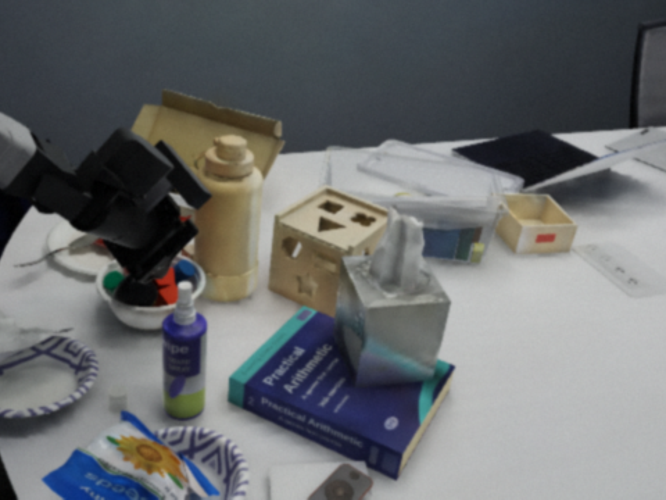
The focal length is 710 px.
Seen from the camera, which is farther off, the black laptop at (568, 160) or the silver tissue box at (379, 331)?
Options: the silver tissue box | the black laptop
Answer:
the black laptop
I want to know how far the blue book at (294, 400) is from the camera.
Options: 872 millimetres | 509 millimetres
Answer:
872 millimetres
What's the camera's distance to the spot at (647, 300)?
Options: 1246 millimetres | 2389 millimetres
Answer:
1246 millimetres
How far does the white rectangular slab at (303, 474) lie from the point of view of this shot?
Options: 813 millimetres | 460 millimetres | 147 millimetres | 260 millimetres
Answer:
813 millimetres
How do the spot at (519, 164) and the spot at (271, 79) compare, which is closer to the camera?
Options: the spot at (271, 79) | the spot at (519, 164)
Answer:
the spot at (519, 164)
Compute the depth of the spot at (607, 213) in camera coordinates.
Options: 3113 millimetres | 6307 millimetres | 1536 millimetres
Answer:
1536 millimetres
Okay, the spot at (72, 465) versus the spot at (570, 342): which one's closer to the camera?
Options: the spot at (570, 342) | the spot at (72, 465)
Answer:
the spot at (72, 465)
